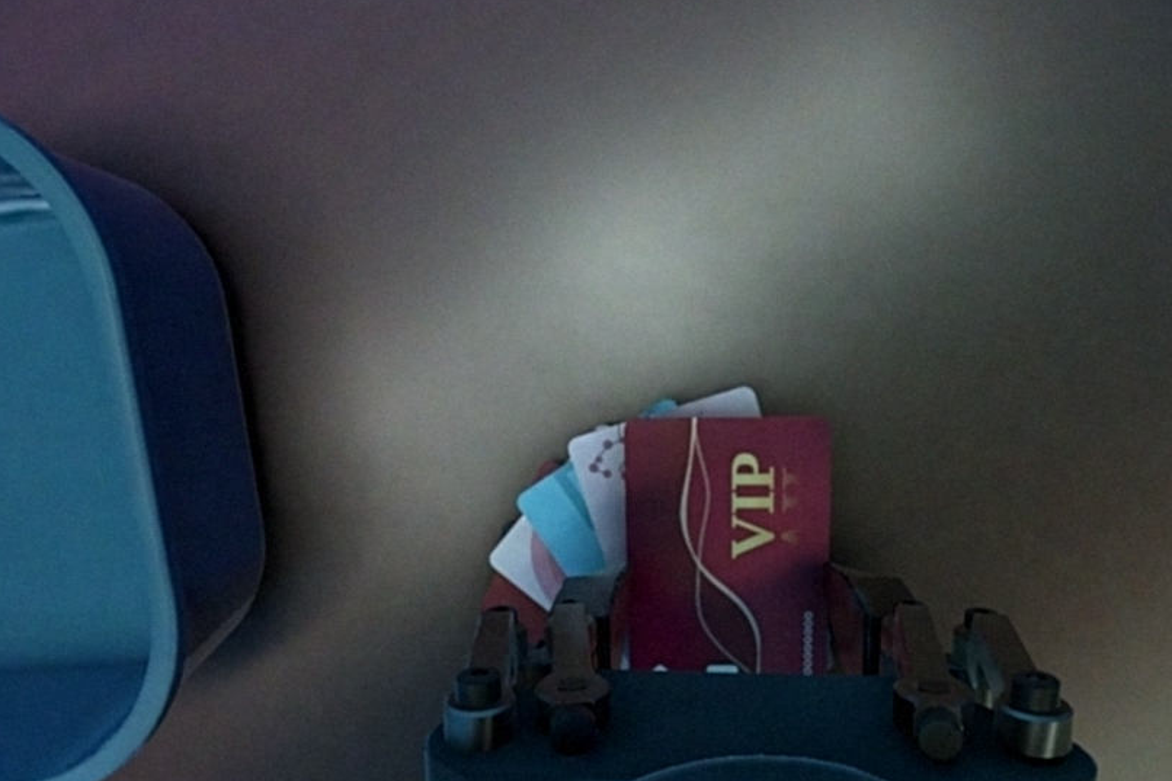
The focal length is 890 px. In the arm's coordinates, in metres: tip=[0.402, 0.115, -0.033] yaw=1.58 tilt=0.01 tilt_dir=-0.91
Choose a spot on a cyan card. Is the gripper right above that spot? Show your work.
Cyan card: at (566, 503)
Spot straight below the gripper: (725, 560)
Gap right in the picture ~ -0.046 m
Gap up in the picture ~ 0.016 m
Picture right, in the arm's axes = (cos(yaw), sin(yaw)) = (cos(1.58), sin(1.58)) = (-0.009, 1.000)
Picture up, in the arm's axes = (-sin(yaw), cos(yaw)) = (-1.000, -0.009)
Move = gap right * picture right + gap up * picture up = -0.046 * (-0.009, 1.000) + 0.016 * (-1.000, -0.009) = (-0.016, -0.046) m
Goal = tip + move = (0.402, 0.115) + (-0.016, -0.046) = (0.386, 0.069) m
Length of the move = sqrt((-0.016)**2 + (-0.046)**2) = 0.049 m
Lined up (within 0.02 m)? 0.049 >= 0.02, so no
